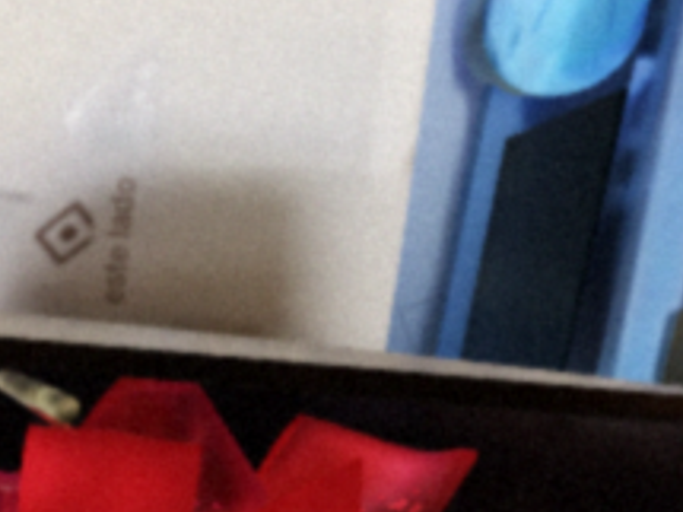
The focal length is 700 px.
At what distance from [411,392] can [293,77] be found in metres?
0.12

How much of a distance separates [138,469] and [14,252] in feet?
0.27

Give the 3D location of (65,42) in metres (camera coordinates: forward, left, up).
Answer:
(0.152, 0.063, 0.049)

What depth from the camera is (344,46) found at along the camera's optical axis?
16.6 cm

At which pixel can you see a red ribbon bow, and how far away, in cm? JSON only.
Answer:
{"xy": [90, 481], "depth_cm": 9.1}

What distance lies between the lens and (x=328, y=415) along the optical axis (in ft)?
0.55

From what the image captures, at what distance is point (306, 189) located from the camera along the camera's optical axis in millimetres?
167

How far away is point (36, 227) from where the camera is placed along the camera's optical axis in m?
0.15

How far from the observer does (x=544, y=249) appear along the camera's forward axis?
85.2 centimetres

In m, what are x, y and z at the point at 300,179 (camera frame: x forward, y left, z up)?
(0.166, 0.011, 0.017)

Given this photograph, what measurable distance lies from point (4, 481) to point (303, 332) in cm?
8.0

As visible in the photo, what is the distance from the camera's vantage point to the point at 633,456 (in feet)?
0.37

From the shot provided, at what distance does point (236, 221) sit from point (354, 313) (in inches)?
1.41

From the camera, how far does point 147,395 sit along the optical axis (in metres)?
0.12

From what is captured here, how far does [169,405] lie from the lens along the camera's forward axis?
0.12 meters
